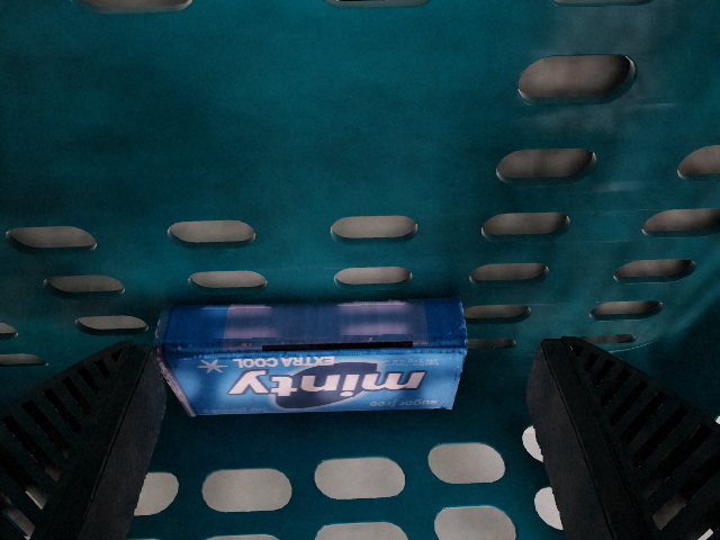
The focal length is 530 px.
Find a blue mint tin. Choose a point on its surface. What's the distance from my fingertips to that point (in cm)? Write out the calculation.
Where the fingertips would meet: at (347, 367), depth: about 13.4 cm
Blue mint tin: at (368, 365), depth: about 13.6 cm
Ahead = object depth - fingertip depth = 13.6 - 13.4 = 0.2 cm
Right of the fingertips: about 0.5 cm
Down from the fingertips: about 0.0 cm
Straight-line distance = sqrt(ahead^2 + right^2 + down^2) = sqrt(0.2^2 + 0.5^2 + 0.0^2) = 0.5 cm
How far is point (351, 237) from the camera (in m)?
0.128
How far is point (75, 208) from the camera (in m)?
0.114
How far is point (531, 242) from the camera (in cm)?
12.7
